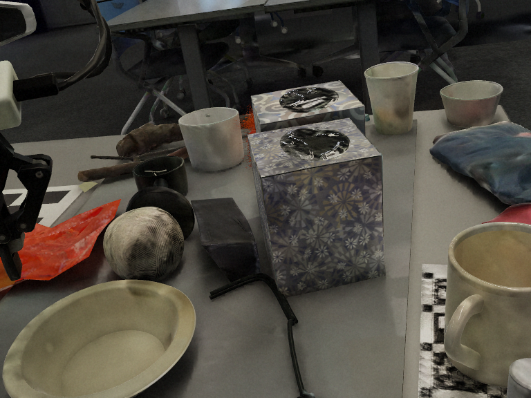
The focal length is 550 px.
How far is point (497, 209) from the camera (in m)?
0.619
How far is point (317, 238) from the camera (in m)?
0.499
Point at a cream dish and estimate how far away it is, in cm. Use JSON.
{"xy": [97, 325], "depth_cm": 51.0}
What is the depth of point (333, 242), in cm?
50.4
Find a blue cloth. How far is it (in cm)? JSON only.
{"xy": [507, 150], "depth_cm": 65.4}
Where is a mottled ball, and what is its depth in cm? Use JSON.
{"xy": [157, 240], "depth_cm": 55.2}
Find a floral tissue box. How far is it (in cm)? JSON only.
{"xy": [337, 198], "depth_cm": 48.5}
